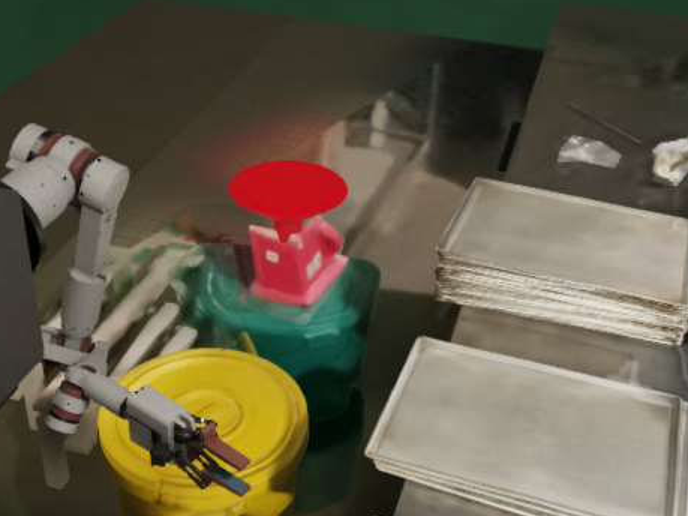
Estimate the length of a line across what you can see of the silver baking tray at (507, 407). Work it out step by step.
True span ≈ 46.4 cm
Opposite edges: (391, 391), (678, 469)
Span in the image = √((678 - 391)² + (469 - 391)²) = 297 px
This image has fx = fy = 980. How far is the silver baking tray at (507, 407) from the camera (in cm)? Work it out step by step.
Depth = focal length · true span / span in the image = 980 · 46.4 / 297 = 153.1 cm
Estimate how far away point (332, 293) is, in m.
2.626
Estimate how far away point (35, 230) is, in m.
1.347
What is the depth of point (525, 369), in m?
1.701
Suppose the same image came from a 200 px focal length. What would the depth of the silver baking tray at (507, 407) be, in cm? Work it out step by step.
Depth = focal length · true span / span in the image = 200 · 46.4 / 297 = 31.2 cm
